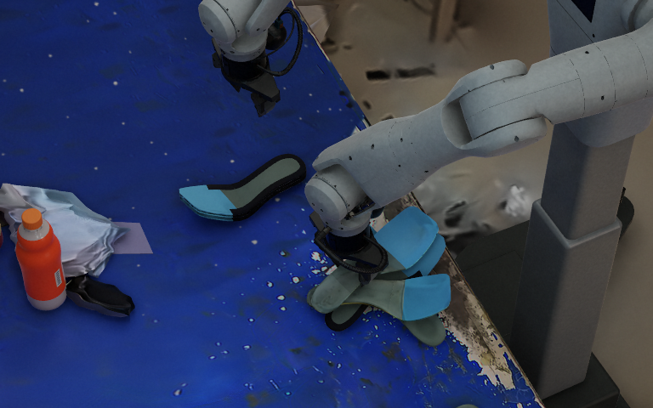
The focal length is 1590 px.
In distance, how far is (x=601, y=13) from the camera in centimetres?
223.8

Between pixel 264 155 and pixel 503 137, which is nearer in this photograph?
pixel 503 137

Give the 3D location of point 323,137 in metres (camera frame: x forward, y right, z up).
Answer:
(2.795, -0.005, 0.117)

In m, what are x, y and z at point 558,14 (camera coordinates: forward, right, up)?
(2.363, 0.344, 0.281)

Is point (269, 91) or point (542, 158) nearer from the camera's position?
point (269, 91)

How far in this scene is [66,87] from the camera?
2860 mm

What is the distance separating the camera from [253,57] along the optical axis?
242.0cm

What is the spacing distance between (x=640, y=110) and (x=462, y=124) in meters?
0.411

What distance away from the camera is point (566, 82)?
2.082 meters

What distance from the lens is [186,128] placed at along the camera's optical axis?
9.193 ft

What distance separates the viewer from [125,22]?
9.739 ft

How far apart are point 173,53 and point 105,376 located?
2.316 feet

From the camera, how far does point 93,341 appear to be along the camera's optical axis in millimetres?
2513

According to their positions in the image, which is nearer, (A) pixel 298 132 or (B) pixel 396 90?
(A) pixel 298 132

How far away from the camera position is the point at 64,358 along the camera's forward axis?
249.2 cm

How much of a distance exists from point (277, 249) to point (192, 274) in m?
0.148

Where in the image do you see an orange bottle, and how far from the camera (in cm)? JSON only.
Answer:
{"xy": [41, 286], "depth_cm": 249.1}

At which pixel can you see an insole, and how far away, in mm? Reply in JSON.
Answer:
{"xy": [223, 197], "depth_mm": 2671}

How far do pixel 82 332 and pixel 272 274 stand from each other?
0.322 m
